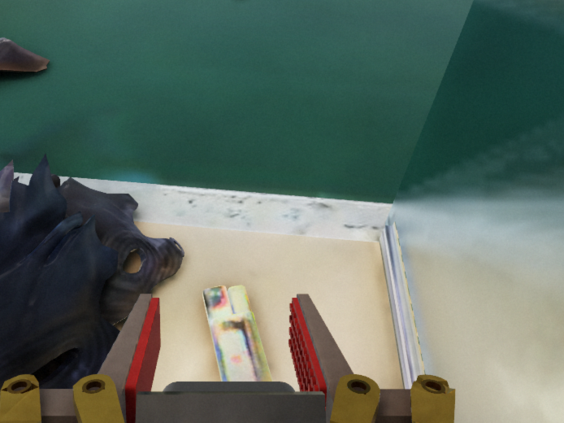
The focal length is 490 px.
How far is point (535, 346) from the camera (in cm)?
15.8
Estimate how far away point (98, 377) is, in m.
0.13
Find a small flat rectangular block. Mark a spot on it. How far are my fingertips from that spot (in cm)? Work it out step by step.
Where the fingertips would meet: at (224, 320), depth ≈ 19.7 cm
Small flat rectangular block: at (232, 315), depth ≈ 27.6 cm
Forward = object depth − fingertip depth = 27.6 − 19.7 = 7.9 cm
Right of the fingertips ≈ 0.5 cm
Down from the fingertips ≈ 2.2 cm
Straight-line distance = √(forward² + right² + down²) = √(7.9² + 0.5² + 2.2²) = 8.2 cm
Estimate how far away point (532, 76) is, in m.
0.17
